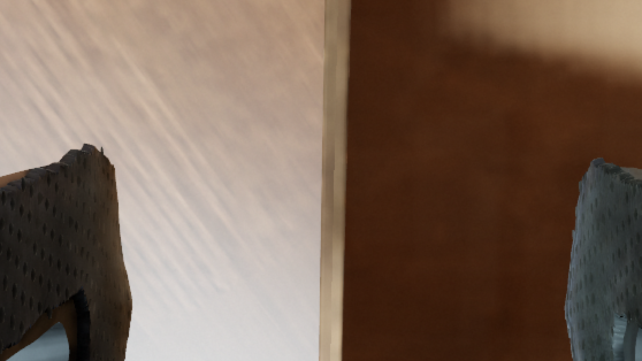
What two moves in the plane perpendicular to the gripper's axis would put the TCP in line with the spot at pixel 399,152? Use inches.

Right: 0.4 inches, down: 1.3 inches.

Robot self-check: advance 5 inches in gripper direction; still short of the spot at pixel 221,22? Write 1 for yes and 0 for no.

0

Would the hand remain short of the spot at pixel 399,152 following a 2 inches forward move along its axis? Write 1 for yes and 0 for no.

1

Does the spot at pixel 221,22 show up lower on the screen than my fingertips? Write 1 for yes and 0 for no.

0.

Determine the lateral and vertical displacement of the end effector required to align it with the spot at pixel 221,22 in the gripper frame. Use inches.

Left: 0.8 inches, down: 0.4 inches.

